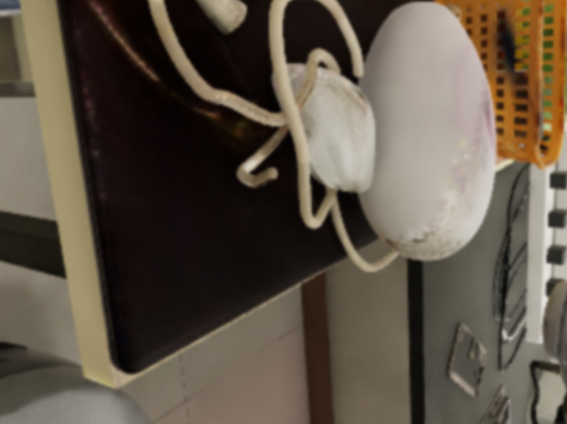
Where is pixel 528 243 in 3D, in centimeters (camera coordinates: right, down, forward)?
(40.8, 5.3, 89.7)

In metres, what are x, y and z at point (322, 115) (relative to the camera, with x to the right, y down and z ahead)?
(0.020, -0.048, 0.279)

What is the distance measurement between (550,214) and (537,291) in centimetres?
13.4

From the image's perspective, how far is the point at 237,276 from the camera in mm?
284

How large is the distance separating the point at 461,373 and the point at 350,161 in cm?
47.7

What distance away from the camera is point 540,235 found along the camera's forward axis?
0.882 meters

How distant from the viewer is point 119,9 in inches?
8.56

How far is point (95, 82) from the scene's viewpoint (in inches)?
8.41

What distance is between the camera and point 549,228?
89.4cm

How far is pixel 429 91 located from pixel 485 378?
1.957 ft

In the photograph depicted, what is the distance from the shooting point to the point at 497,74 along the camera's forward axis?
413mm

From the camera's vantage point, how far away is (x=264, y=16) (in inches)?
11.02

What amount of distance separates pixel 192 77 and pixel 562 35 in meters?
0.368

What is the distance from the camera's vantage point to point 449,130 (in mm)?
304

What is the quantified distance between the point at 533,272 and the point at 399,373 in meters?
0.668

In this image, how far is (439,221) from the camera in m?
0.316

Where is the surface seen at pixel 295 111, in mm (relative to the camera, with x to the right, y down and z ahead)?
(6, -41, 230)
